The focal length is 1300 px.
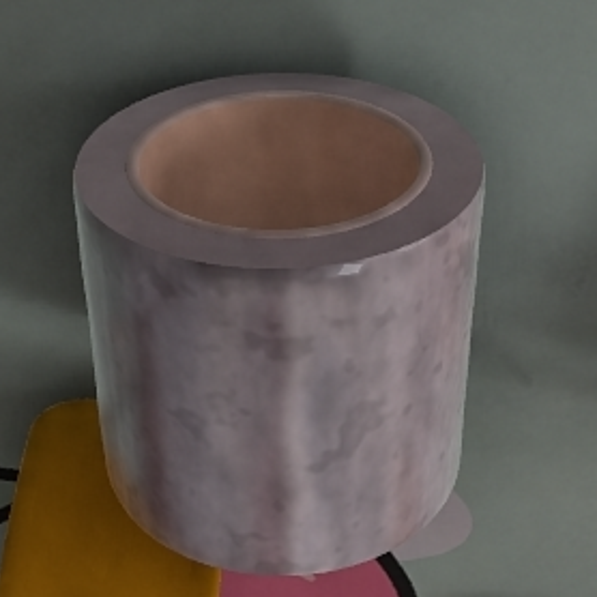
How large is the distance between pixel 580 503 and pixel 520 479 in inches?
0.44

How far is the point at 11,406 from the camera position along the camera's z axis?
194mm

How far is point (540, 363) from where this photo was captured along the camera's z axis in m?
0.190

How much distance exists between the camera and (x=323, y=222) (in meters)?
0.166

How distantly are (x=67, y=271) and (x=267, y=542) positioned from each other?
0.179ft

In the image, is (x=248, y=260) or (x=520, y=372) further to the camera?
(x=520, y=372)

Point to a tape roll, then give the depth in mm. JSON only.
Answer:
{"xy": [290, 439], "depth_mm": 138}

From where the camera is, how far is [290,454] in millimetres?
139

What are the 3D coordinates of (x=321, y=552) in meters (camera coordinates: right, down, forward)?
(0.003, 0.029, 0.148)

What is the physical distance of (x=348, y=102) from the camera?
156 mm

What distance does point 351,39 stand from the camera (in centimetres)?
16.1

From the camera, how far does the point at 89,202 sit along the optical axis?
13.7 cm

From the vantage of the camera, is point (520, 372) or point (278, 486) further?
point (520, 372)

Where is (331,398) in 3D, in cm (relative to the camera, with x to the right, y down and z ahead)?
(0.3, 1.0, 13.5)

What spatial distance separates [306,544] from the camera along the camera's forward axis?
0.481 feet

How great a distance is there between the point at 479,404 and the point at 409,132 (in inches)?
2.31

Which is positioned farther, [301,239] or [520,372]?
[520,372]

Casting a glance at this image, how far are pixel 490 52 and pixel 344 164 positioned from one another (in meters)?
0.023
